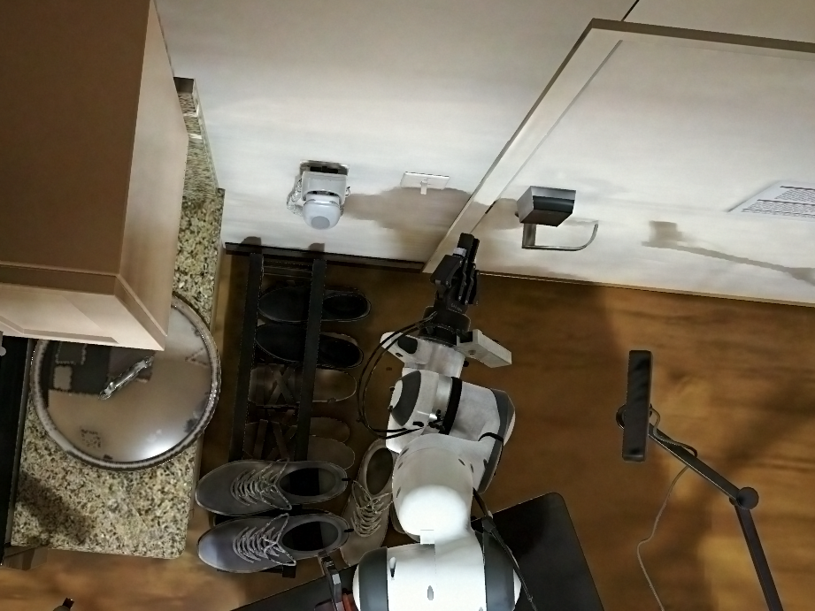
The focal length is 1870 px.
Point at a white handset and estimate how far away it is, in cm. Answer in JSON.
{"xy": [326, 206], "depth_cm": 277.5}
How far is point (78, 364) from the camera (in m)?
3.097
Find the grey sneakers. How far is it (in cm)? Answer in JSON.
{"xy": [286, 485], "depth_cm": 363.0}
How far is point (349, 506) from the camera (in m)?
3.945
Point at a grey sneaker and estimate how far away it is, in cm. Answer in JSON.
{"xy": [285, 538], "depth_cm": 361.8}
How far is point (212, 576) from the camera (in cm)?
394.7
